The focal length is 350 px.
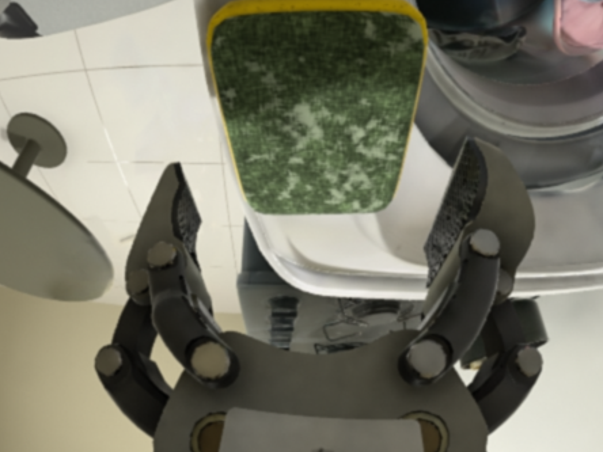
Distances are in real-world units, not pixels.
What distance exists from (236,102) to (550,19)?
54.1cm

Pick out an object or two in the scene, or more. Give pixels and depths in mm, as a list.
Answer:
- beige printed cloth [497,49]: 346 mm

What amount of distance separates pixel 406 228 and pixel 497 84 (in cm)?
21.6

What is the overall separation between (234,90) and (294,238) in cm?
13.1

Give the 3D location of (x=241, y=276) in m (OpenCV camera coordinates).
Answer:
(-0.084, 0.070, 0.480)

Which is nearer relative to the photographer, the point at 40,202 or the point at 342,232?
the point at 342,232

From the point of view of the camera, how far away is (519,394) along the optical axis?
0.07 meters

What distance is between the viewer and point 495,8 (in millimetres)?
403

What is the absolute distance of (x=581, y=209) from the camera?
282 millimetres

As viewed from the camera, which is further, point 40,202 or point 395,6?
point 40,202

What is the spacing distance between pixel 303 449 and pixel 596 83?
449 mm

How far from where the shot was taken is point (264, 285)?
47.5 cm

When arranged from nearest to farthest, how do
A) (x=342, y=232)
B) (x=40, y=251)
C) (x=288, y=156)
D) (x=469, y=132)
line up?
(x=288, y=156) → (x=342, y=232) → (x=469, y=132) → (x=40, y=251)

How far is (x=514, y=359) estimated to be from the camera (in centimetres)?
7.3

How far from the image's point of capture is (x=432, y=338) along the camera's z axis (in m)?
0.07

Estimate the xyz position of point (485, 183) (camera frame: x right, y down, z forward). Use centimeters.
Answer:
(4.8, -1.0, 8.2)

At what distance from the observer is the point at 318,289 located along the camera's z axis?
26.4cm

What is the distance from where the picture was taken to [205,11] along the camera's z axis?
0.340 feet
